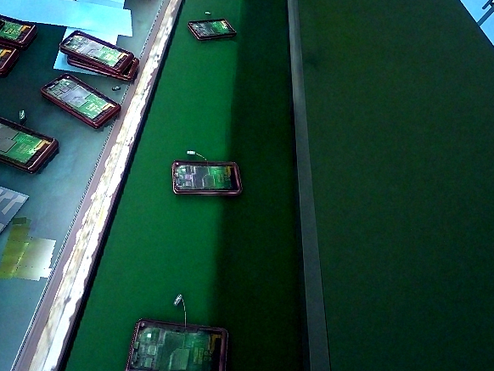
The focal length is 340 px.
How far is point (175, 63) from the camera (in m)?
0.694
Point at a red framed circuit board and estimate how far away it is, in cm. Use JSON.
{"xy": [152, 350], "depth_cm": 37.4}
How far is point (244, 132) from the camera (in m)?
0.637
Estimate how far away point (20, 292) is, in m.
0.366
